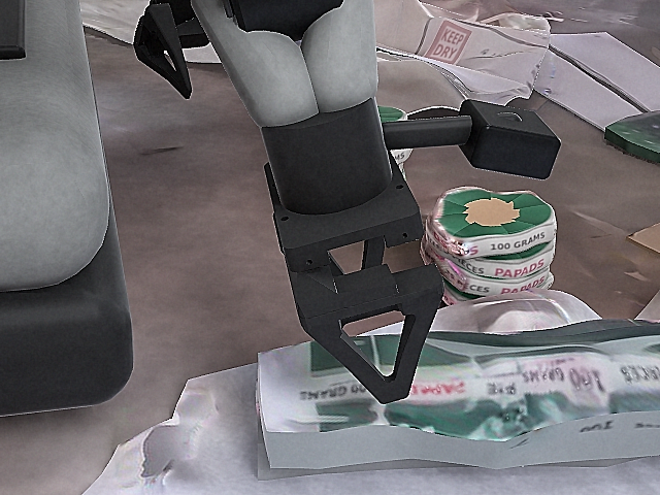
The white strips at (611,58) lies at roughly 131.5 centimeters from the camera.
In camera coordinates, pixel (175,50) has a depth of 88.6 centimeters.
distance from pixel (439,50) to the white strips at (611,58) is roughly 23.5 centimeters
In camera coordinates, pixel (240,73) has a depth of 47.6 centimeters.
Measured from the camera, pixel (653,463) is 60.9 centimeters away.
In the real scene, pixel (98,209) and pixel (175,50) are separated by 39.5 centimeters, point to point.
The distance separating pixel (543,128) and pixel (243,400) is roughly 26.1 centimeters.
